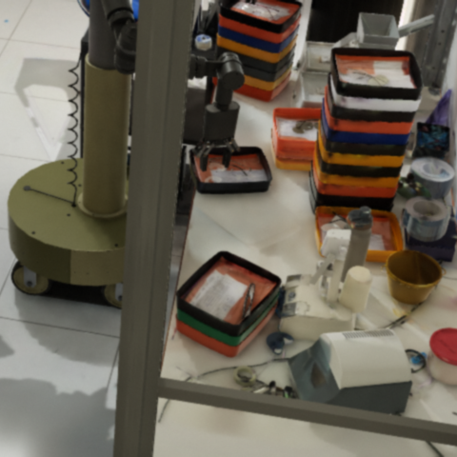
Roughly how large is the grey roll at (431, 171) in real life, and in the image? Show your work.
True span ≈ 13.9 cm
Edges: (418, 157), (450, 190)
Span in the image = sqrt((450 - 418)^2 + (190 - 157)^2) = 46 px
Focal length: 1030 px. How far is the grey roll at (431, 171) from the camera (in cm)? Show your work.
Depth = focal length * true span / span in the image = 1030 * 13.9 / 46 = 311.2 cm
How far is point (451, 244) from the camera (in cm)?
274.8
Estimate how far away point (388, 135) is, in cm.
273.3
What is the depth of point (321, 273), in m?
2.450
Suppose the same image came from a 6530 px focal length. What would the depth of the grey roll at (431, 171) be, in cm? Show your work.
Depth = focal length * true span / span in the image = 6530 * 13.9 / 46 = 1973.2 cm
